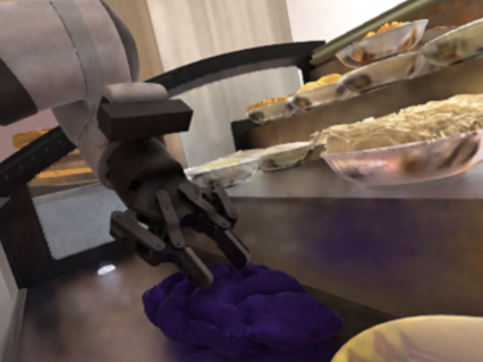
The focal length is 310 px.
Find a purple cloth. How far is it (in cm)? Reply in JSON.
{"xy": [174, 306], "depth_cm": 27.4}
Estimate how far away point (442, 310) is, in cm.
22.0
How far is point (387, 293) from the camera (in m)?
0.255
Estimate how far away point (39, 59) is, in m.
0.277
